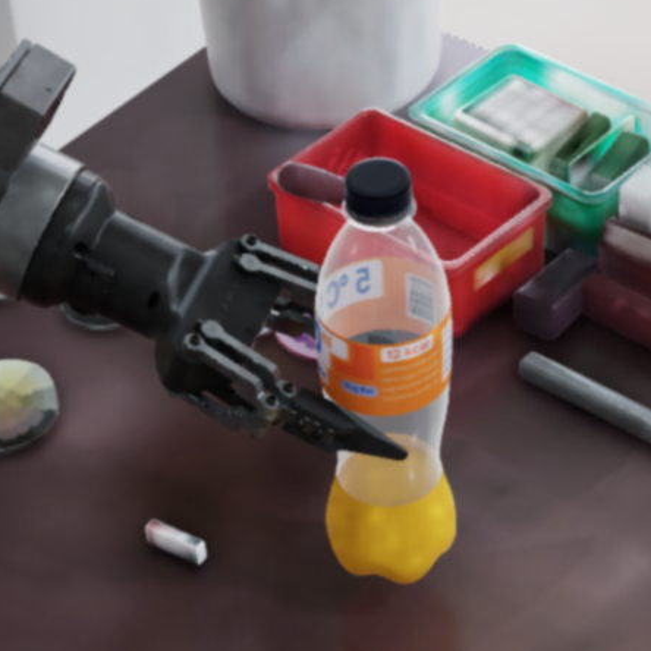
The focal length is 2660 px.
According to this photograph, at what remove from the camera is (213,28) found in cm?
166.8

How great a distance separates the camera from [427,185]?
1.59m

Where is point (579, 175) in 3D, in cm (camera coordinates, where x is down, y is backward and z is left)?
(-8.8, -155.5, -14.9)

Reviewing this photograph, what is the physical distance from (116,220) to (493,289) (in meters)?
0.31

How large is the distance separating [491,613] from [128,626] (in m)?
0.19

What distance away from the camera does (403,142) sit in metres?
1.59

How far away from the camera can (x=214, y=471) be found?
144.8 centimetres

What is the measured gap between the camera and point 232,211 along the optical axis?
1624 mm

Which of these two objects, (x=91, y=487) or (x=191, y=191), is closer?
(x=91, y=487)

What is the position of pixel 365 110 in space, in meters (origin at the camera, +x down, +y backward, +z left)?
(-0.128, -1.596, -0.024)

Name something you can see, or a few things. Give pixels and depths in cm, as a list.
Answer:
- clear bottle [383,295]: 121.4 cm
- grey bar [596,402]: 145.4 cm
- dark red bar [631,285]: 151.7 cm

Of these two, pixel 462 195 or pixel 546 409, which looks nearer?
pixel 546 409

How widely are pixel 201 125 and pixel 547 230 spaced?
10.14 inches

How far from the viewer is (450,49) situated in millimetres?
1741

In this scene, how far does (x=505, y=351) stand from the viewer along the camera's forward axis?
1.51 metres

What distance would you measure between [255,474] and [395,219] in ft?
0.93

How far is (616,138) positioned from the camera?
5.142ft

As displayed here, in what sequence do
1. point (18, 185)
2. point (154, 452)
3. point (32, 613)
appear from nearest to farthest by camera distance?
point (18, 185) → point (32, 613) → point (154, 452)
